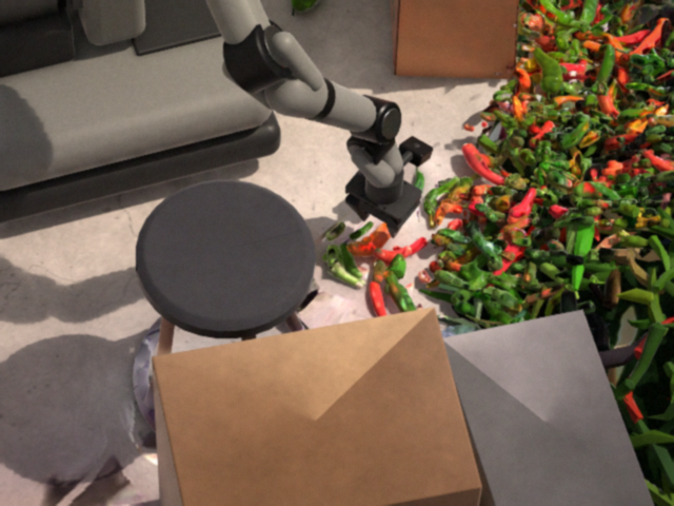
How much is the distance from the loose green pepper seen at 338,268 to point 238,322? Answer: 1.6 ft
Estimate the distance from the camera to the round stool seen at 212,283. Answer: 11.1 ft
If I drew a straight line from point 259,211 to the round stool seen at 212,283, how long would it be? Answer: 0.4 ft
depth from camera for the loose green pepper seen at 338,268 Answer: 12.5 ft
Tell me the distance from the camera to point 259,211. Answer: 11.4 ft
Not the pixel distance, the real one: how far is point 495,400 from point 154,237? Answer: 1.7 ft
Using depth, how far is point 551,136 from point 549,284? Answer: 0.9 ft
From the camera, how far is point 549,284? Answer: 12.3 ft
